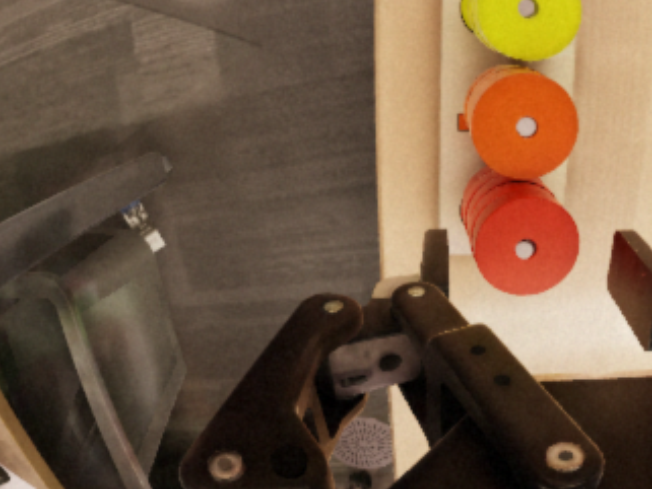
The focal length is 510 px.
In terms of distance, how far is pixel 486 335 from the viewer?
87 millimetres

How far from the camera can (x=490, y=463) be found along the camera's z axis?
0.068m

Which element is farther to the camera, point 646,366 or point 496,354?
point 646,366

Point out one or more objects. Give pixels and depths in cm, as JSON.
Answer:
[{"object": "yellow disc", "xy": [559, 15], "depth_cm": 14.9}, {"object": "red disc", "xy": [492, 222], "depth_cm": 16.1}, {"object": "orange disc", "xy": [492, 145], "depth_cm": 16.1}]

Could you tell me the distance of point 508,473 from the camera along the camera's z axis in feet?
0.213

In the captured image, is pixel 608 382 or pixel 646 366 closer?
pixel 608 382

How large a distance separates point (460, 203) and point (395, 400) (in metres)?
0.124

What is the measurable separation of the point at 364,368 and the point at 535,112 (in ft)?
0.335

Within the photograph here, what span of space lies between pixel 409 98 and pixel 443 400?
0.503ft

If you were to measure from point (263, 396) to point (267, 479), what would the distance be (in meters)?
0.019

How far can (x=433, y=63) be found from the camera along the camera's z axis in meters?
0.204

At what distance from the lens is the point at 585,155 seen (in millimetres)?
205

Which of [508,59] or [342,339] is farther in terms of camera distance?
[508,59]

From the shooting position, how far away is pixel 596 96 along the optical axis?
19.4cm

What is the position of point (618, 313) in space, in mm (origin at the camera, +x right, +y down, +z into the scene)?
(150, 36, 232)

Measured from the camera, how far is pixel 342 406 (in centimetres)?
11.3

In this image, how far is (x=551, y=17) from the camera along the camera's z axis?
0.150 meters

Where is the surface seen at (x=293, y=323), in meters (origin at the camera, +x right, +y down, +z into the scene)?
(-0.007, 0.016, 0.105)
